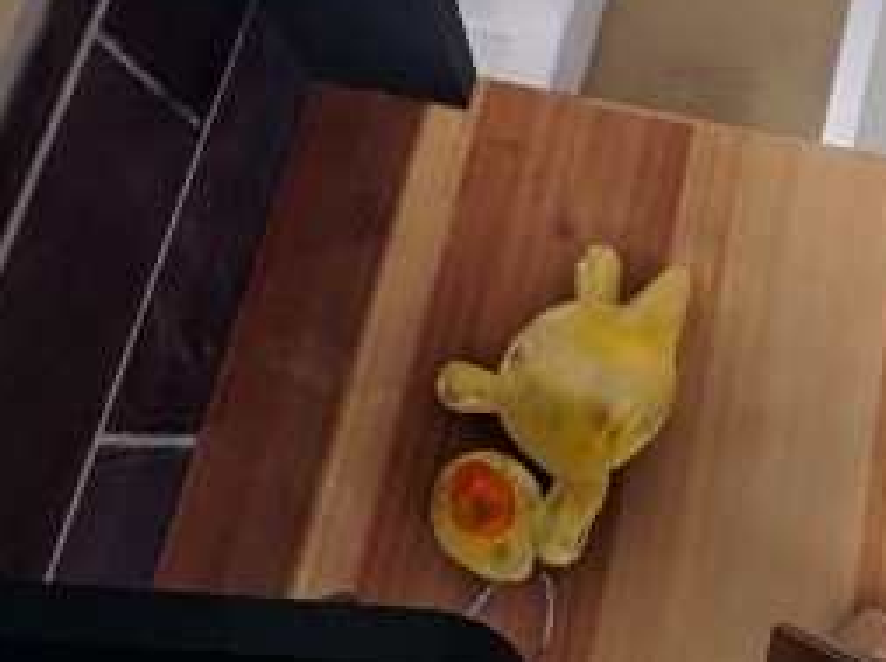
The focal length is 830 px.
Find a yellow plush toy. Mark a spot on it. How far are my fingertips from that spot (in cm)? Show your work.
Where the fingertips would meet: pixel (561, 627), depth ≈ 14.9 cm
Yellow plush toy: pixel (569, 411), depth ≈ 17.8 cm
Ahead = object depth - fingertip depth = 17.8 - 14.9 = 2.9 cm
Right of the fingertips ≈ 0.2 cm
Down from the fingertips ≈ -3.3 cm
Straight-line distance = √(ahead² + right² + down²) = √(2.9² + 0.2² + (-3.3)²) = 4.4 cm
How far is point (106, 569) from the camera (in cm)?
18.1
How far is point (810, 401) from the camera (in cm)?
21.3
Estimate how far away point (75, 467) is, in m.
0.162
